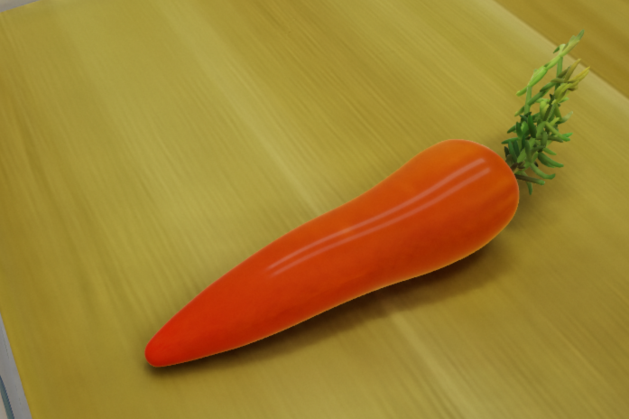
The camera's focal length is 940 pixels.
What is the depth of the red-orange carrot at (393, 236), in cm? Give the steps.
Real size ~ 3.6 cm
Opposite edges: (363, 192), (419, 275)
Apparent size = sqrt((419 - 363)**2 + (275 - 192)**2) = 100 px
Distance = focal length * real size / apparent size = 940 * 3.6 / 100 = 33.8 cm
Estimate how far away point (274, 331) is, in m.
0.33
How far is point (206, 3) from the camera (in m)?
0.53
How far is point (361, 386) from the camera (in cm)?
32.3
